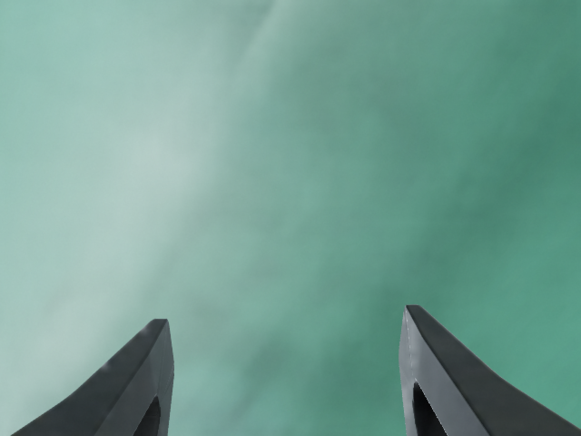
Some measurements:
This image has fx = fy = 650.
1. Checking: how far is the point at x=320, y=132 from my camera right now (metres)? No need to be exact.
Around 0.17 metres.
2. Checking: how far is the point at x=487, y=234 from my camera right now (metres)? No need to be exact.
Around 0.19 metres.
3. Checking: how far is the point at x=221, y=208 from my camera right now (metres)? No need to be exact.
Around 0.18 metres.
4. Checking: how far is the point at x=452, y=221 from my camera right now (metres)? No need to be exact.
Around 0.18 metres.
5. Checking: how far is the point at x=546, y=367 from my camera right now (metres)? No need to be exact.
Around 0.21 metres.
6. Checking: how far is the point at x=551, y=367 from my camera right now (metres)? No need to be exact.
Around 0.21 metres.
